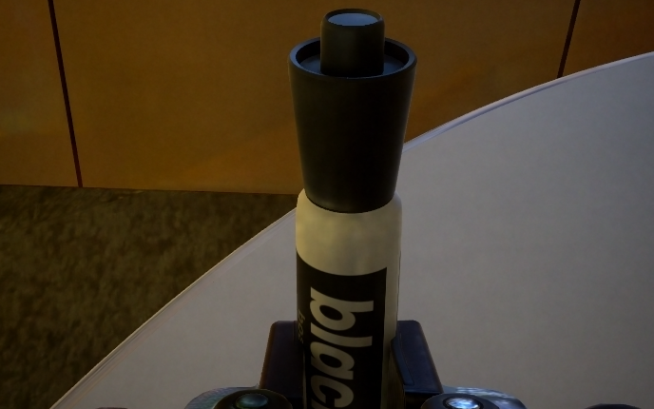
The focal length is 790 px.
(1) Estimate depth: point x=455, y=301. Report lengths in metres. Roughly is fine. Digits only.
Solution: 0.28
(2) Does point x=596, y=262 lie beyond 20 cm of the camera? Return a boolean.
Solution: true
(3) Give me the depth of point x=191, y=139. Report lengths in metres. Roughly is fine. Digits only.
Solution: 1.51
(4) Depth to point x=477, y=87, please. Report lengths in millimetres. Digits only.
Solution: 1452
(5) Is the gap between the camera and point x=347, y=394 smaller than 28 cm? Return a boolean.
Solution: true
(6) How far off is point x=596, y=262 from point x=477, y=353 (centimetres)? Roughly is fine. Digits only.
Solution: 7
